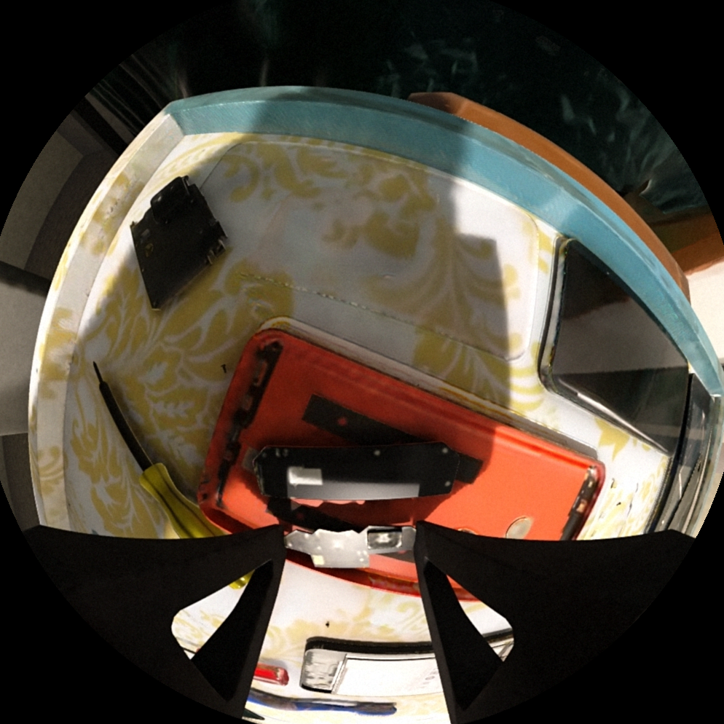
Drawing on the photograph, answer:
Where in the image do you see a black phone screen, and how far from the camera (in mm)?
[609,366], 81 mm

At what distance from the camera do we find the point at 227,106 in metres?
0.08

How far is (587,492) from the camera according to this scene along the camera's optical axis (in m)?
0.08

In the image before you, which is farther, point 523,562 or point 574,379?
point 574,379

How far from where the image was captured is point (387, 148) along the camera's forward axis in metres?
0.09

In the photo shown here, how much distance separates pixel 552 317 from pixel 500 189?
6.3 centimetres

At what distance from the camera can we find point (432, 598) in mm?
48

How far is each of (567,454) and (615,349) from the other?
0.05 meters

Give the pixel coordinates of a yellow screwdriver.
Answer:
[174, 501]

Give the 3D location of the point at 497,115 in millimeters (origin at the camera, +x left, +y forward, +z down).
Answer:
(-76, 84, -136)

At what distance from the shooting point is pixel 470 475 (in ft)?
0.28

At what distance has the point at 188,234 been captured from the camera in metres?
0.09

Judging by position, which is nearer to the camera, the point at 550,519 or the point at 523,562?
the point at 523,562

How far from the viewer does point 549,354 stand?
83 millimetres

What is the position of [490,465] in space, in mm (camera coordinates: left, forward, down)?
(-48, 85, 39)

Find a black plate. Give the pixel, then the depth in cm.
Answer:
(175, 222), 8.9 cm

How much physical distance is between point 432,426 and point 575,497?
0.09 metres

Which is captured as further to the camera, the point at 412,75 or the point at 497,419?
the point at 412,75

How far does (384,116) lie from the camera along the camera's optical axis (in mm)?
75

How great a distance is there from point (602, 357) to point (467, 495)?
0.277ft
